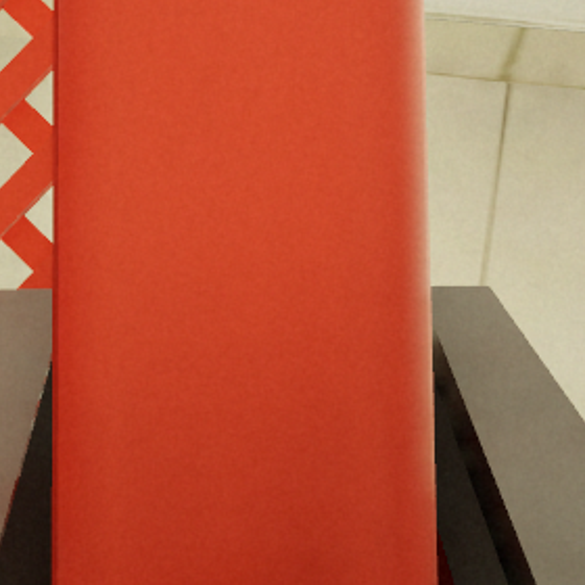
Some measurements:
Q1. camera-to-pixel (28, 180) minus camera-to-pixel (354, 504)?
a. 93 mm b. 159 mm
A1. a.

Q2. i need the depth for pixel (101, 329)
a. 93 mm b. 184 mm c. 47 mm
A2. c.

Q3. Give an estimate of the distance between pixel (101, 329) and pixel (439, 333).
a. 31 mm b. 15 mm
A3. a.

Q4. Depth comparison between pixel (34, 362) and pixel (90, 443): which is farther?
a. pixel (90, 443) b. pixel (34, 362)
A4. b.

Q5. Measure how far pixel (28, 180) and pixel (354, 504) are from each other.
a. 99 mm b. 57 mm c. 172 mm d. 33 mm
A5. a.

